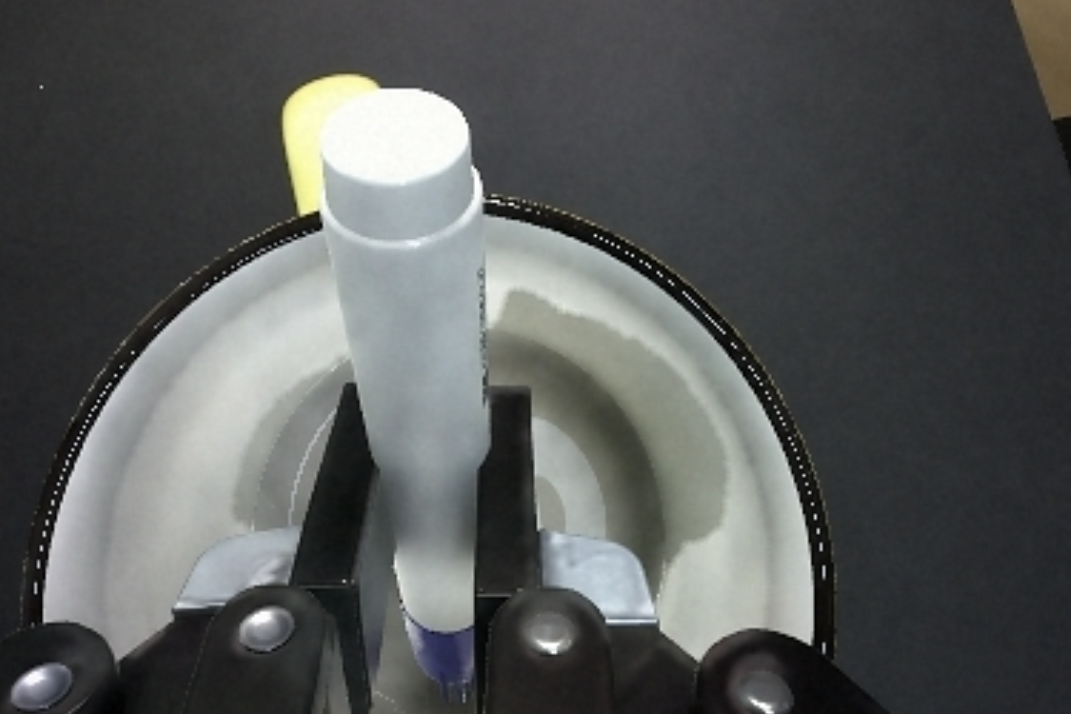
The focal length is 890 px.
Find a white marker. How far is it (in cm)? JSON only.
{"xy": [381, 264], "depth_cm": 7.6}
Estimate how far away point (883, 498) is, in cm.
19.1
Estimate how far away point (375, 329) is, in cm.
8.3
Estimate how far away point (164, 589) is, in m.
0.130
